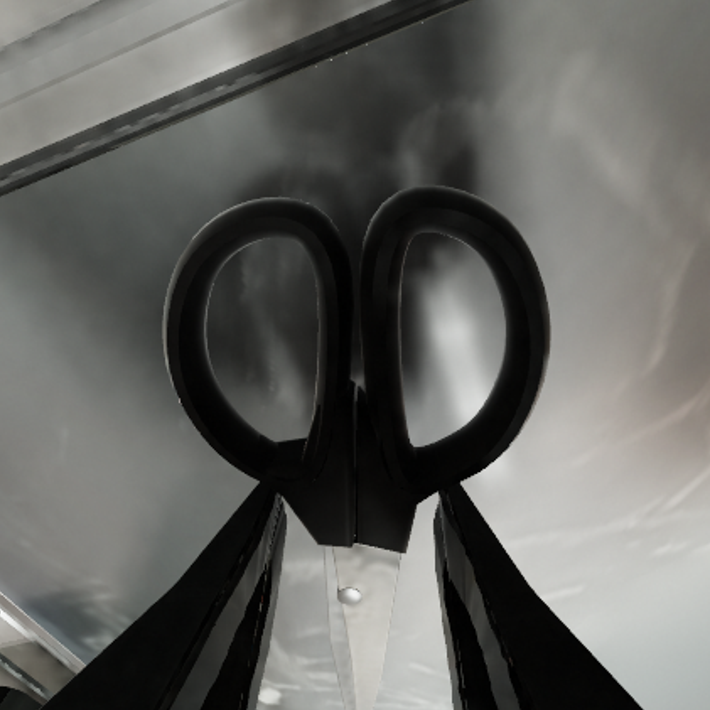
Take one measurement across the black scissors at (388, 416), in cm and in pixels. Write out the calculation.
Real span ≈ 6.2 cm
Endpoints: (263, 483), (551, 330)
Span in pixels = √((551 − 263)² + (483 − 330)²) = 326 px
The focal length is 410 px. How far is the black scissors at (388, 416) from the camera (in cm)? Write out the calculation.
Distance = focal length × real span ÷ span in pixels = 410 × 6.2 ÷ 326 = 7.8 cm
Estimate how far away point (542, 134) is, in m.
0.09
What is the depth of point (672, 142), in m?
0.09
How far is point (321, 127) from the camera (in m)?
0.09
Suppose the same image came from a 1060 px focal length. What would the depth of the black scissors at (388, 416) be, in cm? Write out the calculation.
Distance = focal length × real span ÷ span in pixels = 1060 × 6.2 ÷ 326 = 20.2 cm
